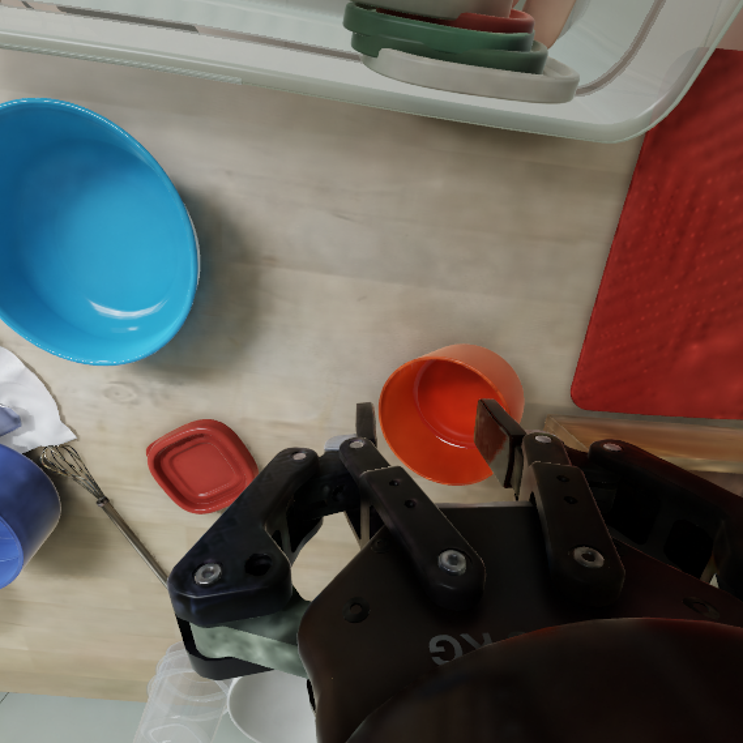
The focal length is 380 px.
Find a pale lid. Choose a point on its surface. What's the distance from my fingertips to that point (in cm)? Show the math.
Where the fingertips would meet: pixel (424, 419), depth ≈ 17.0 cm
Pale lid: pixel (402, 68), depth ≈ 16.6 cm
Forward = object depth - fingertip depth = 16.6 - 17.0 = -0.4 cm
Right of the fingertips ≈ -0.9 cm
Down from the fingertips ≈ -15.5 cm
Distance = √(forward² + right² + down²) = √((-0.4)² + (-0.9)² + (-15.5)²) = 15.5 cm
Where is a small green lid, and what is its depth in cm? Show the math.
Position in the image: (507, 62)
Edges: (353, 49), (547, 57)
Size in the image = √((547 - 353)² + (57 - 49)²) = 194 px
Real size ≈ 8.8 cm
Distance = focal length · real size / size in the image = 380 · 8.8 / 194 = 17.2 cm
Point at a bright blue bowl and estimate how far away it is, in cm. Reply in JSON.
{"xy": [76, 210], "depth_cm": 20.6}
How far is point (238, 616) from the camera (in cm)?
7.3
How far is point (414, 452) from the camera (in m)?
0.228
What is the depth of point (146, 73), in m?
0.186
